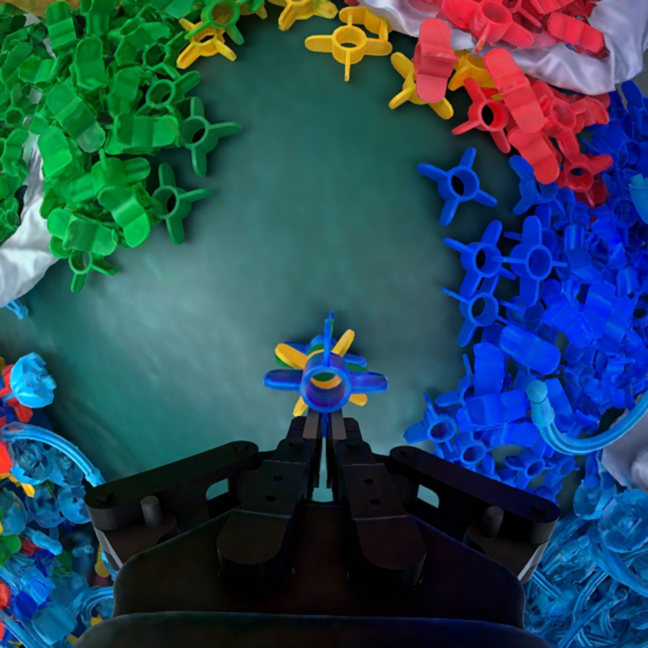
Depth estimate for the yellow connector at (380, 49), please. I need it in mm. 161mm
The green connector at (233, 5) — depth (mm)? 135mm
what is distance of the red connectors at (549, 119) to the camera
I need it in mm. 143mm
camera to the blue connector at (314, 392) longer than camera to the spot at pixel (273, 438)? No
How far into the scene is the spot at pixel (378, 75), counting from the camera (mm)? 175mm
does the camera sit more than 490mm from the spot at pixel (469, 466) No
How far back from the lens is the spot at pixel (379, 482) (mm)? 76mm
Distance, the red connectors at (549, 119) to the spot at pixel (379, 482) (mm)? 218mm
